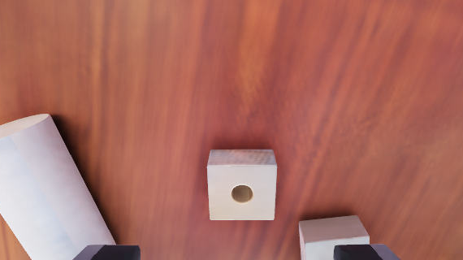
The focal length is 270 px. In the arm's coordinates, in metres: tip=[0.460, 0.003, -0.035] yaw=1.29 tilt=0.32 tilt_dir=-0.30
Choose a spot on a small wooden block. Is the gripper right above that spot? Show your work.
Small wooden block: pixel (230, 183)
Going straight down, the gripper lands at: (238, 176)
Offset right in the image ≈ -0.004 m
Offset up in the image ≈ 0.006 m (measured in the arm's xy plane; from this camera angle, the point appears below the landing spot)
Image right, in the arm's axes = (cos(yaw), sin(yaw)) = (cos(1.29), sin(1.29)) = (0.277, 0.961)
Image up, in the arm's axes = (-sin(yaw), cos(yaw)) = (-0.961, 0.277)
Move = offset right · image right + offset up · image up = -0.004 · (0.277, 0.961) + 0.006 · (-0.961, 0.277) = (-0.007, -0.002) m
Goal = tip + move = (0.460, 0.003) + (-0.007, -0.002) = (0.453, 0.001) m
Distance to move = √((-0.007)² + (-0.002)²) = 0.007 m
Lined up (within 0.02 m)? 0.007 < 0.02, so yes
